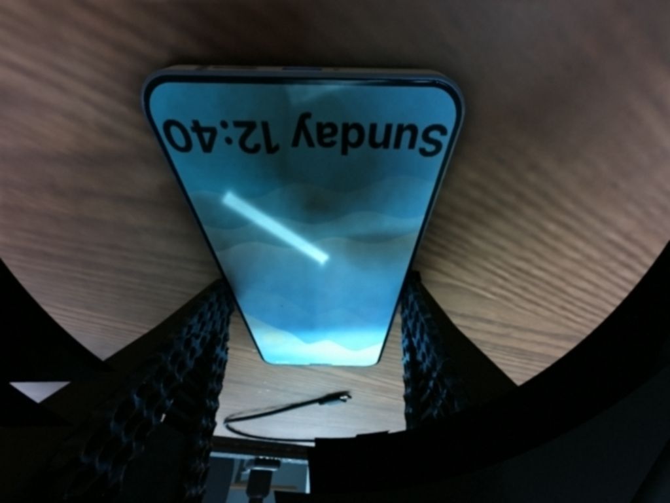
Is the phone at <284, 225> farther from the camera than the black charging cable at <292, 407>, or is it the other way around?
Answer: The black charging cable.
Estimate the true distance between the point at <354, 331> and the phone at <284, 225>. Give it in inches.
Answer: About 2.9 inches.
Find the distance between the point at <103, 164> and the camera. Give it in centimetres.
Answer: About 7.6 centimetres.
